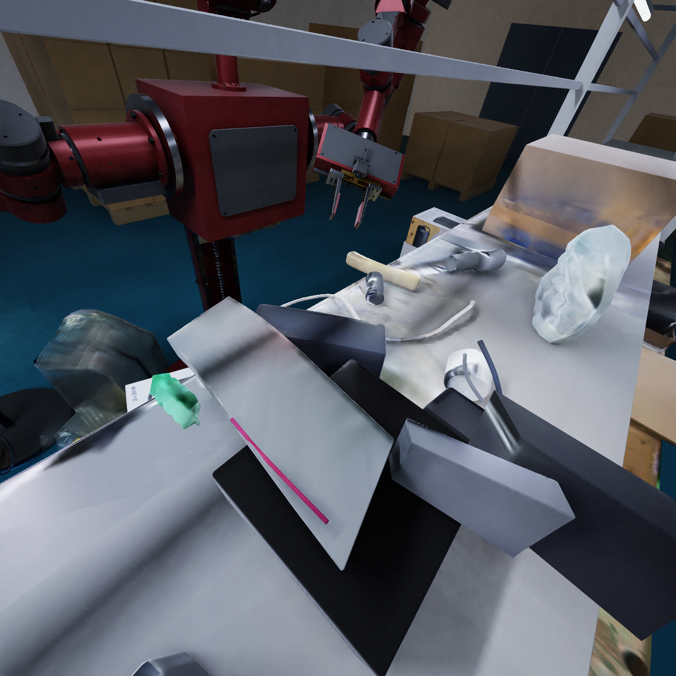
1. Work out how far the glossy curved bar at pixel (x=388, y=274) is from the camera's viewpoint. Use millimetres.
509mm
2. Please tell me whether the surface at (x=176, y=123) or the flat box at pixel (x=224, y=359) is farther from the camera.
the surface at (x=176, y=123)
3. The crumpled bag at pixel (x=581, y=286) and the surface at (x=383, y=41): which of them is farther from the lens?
the surface at (x=383, y=41)
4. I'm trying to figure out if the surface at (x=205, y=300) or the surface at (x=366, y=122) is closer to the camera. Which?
the surface at (x=366, y=122)
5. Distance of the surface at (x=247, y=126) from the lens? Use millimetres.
635mm
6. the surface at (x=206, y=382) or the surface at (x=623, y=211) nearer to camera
the surface at (x=206, y=382)
